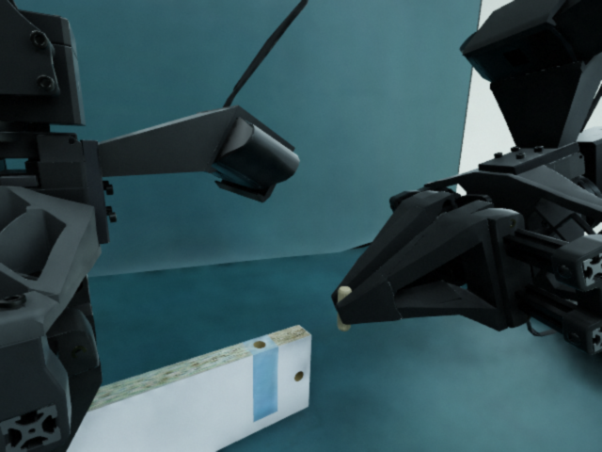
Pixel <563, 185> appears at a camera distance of 15.7cm.
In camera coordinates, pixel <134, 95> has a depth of 43.0cm.
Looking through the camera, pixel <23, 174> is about 12.0cm away.
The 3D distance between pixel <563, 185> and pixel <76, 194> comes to 20.8cm.
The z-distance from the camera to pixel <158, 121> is 44.7cm.
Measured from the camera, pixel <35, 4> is 37.5cm away.
